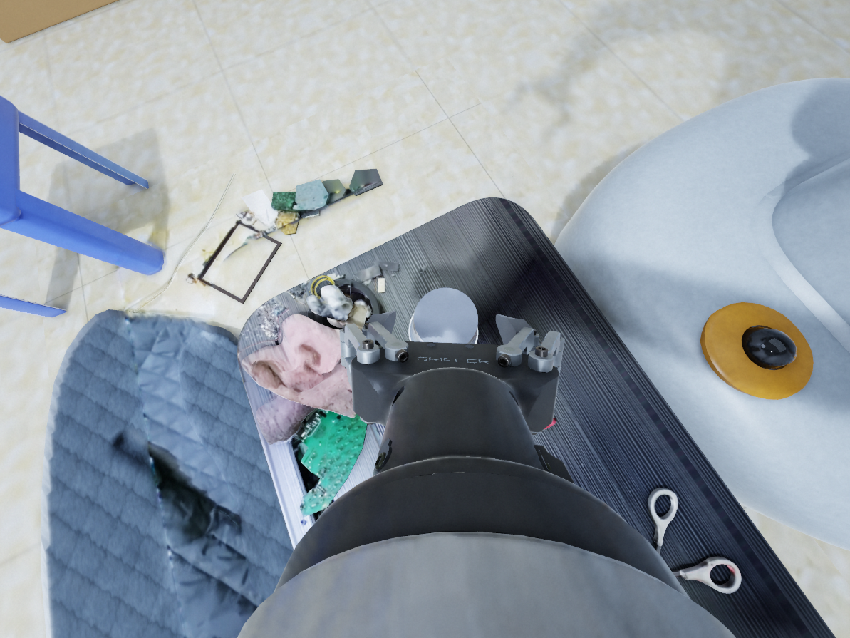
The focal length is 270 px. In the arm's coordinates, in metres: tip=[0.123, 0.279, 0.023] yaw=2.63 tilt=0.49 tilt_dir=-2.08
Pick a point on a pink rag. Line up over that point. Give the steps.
Pink rag: at (320, 376)
Spot straight below the gripper: (442, 325)
Error right in the image ≈ -0.123 m
Error up in the image ≈ -0.060 m
Image right, in the arm's axes = (cos(yaw), sin(yaw)) = (cos(2.63), sin(2.63)) = (-0.872, 0.490)
Image up, in the arm's axes = (-sin(yaw), cos(yaw)) = (-0.490, -0.872)
Move = error right * image right + error up * image up = -0.123 * (-0.872, 0.490) + (-0.060) * (-0.490, -0.872) = (0.137, -0.008) m
Target = tip + move = (0.123, 0.279) + (0.137, -0.008) = (0.260, 0.271) m
Length of the move = sqrt(0.137^2 + (-0.008)^2) = 0.137 m
Already lined up (within 0.02 m)? 0.137 >= 0.02, so no
